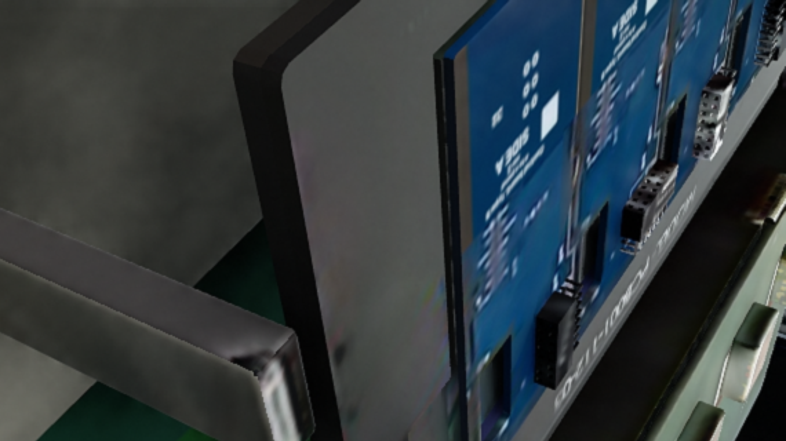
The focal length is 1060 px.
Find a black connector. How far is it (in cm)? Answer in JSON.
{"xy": [651, 203], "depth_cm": 24.3}
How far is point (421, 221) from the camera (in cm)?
16.0
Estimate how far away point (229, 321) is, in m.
0.150
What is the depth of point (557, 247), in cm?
21.3
